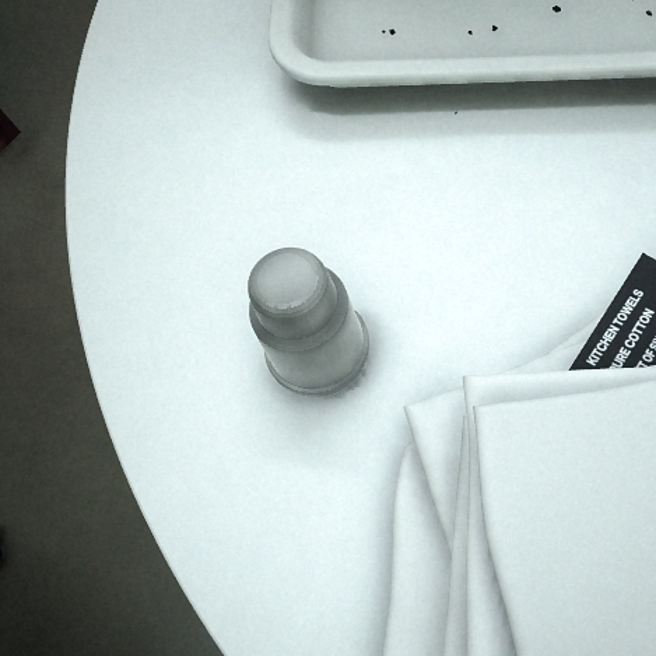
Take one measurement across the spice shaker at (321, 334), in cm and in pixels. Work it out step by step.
True size ~ 4.2 cm
Edge pixels: (265, 360), (360, 317)
Size in the image = sqrt((360 - 265)**2 + (360 - 317)**2) = 104 px
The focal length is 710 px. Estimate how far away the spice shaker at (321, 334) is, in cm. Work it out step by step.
Depth = focal length * true size / size in the image = 710 * 4.2 / 104 = 28.7 cm
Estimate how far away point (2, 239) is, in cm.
118.5
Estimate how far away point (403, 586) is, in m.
0.259
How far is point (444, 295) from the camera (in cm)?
32.2
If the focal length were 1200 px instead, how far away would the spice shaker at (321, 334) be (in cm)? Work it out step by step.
Depth = focal length * true size / size in the image = 1200 * 4.2 / 104 = 48.5 cm
